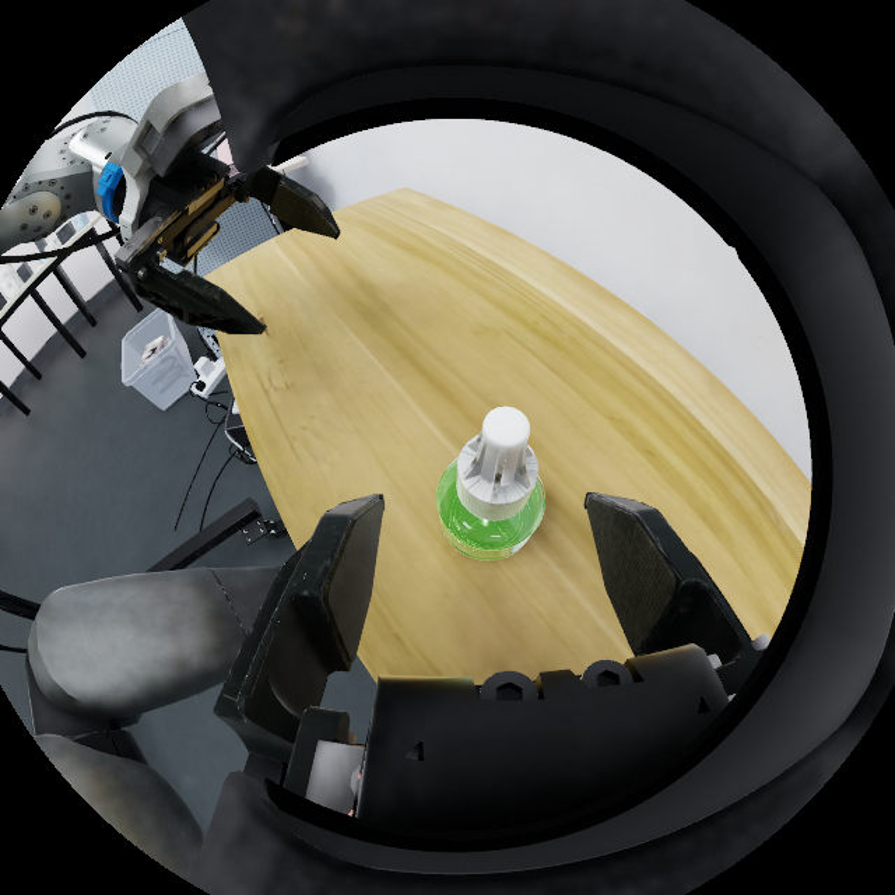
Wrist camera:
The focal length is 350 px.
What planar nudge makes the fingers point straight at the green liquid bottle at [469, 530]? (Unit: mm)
5 mm to the left and 22 mm down in the gripper's own frame.
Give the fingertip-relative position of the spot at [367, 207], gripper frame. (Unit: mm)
Go 118 mm to the left, 181 mm up and 354 mm forward.
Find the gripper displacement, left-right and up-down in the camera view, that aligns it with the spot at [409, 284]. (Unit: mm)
Needs 47 mm to the left and 71 mm up to point at the spot at [409, 284].
